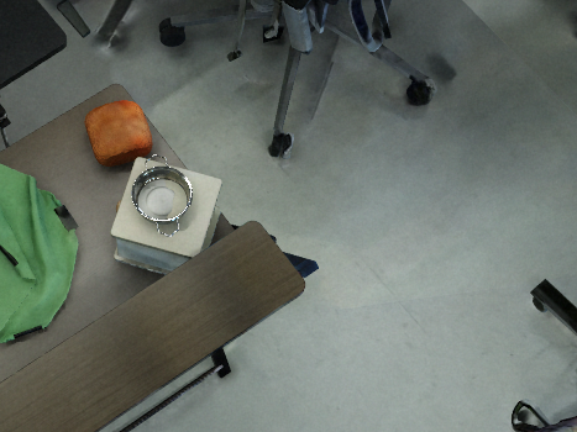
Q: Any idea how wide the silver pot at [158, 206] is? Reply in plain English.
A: I'd estimate 0.10 m.
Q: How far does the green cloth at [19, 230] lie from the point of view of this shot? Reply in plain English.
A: 1.89 m or so.
